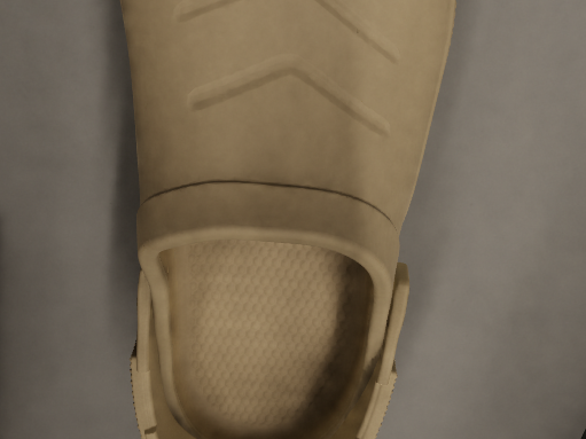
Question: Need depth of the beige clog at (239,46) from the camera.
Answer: About 5.6 inches from the camera.

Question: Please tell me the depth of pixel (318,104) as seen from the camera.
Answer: Maybe 5.8 inches.

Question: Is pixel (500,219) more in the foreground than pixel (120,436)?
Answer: yes

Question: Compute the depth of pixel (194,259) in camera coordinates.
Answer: 8.6 inches.

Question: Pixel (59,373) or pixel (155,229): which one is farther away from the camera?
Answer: The farther one is pixel (59,373).

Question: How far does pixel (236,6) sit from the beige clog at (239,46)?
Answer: Around 0.4 inches.

